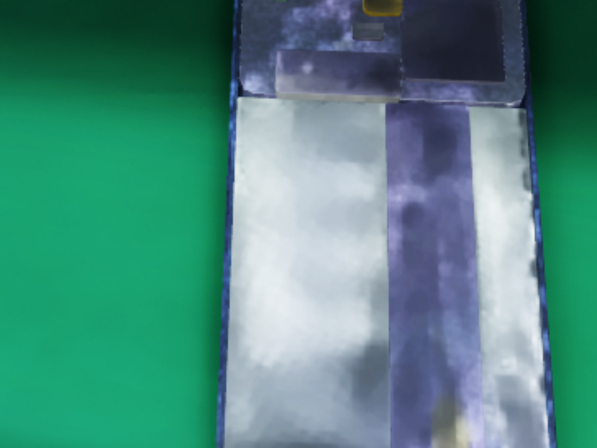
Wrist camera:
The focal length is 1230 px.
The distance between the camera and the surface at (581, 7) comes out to 0.328 m.
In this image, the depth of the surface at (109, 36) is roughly 0.315 m.
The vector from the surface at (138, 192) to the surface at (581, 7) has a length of 0.127 m.
